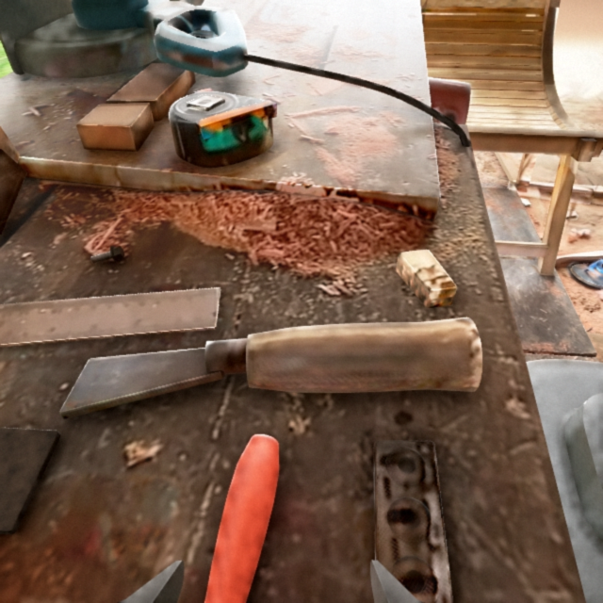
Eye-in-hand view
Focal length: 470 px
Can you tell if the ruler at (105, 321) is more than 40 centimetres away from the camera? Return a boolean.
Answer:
False
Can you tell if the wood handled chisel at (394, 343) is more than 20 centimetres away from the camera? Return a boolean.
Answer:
True
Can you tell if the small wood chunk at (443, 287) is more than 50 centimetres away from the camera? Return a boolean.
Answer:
False
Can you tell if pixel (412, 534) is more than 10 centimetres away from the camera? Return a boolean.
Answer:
True
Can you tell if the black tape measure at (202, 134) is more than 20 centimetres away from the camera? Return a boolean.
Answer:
True
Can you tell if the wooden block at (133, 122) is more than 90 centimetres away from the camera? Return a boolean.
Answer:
False
